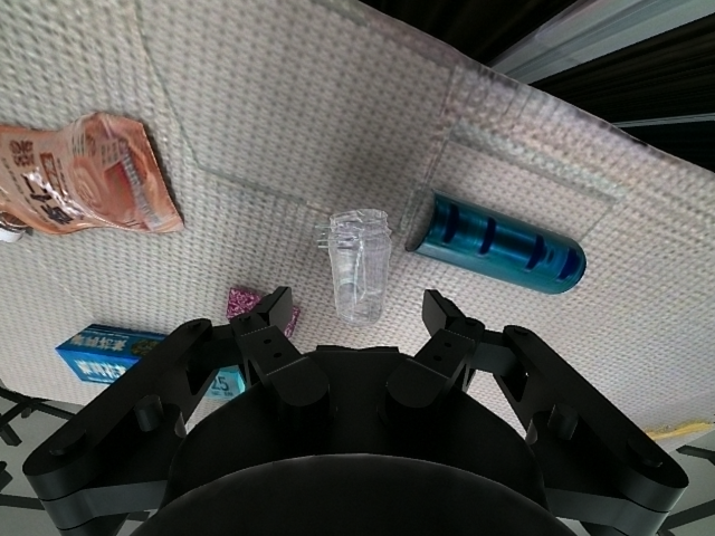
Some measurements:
What is the depth value of the spot at (679,426), in cm?
Answer: 41.3 centimetres
Does the orange spout pouch located at (39,182) or the spot at (616,239) sit farther from the camera?
Answer: the spot at (616,239)
Work out how far the orange spout pouch located at (39,182) is from the teal half cylinder located at (508,242). I need it in cm.
Answer: 44.3 centimetres
Tell which is farther away: the spot at (435,422) or the teal half cylinder located at (508,242).
Answer: the teal half cylinder located at (508,242)
What's the z-distance of the clear plastic container located at (355,236) from the camera, in cm?
Answer: 19.4 centimetres
